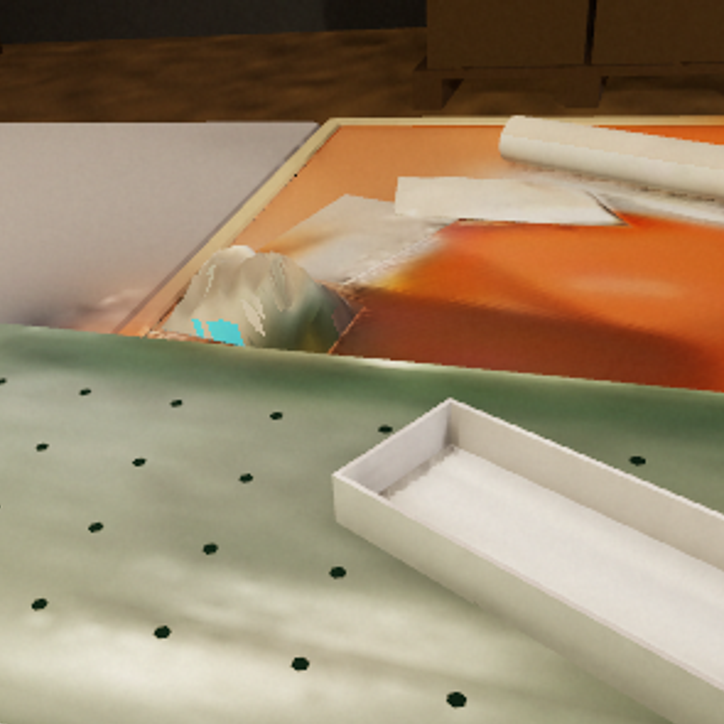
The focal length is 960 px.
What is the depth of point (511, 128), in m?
0.627
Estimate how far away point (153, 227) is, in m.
0.632
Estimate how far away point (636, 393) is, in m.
0.334
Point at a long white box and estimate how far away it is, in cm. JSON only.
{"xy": [465, 494], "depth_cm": 29.8}
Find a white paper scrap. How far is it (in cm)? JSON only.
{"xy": [573, 212], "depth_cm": 55.6}
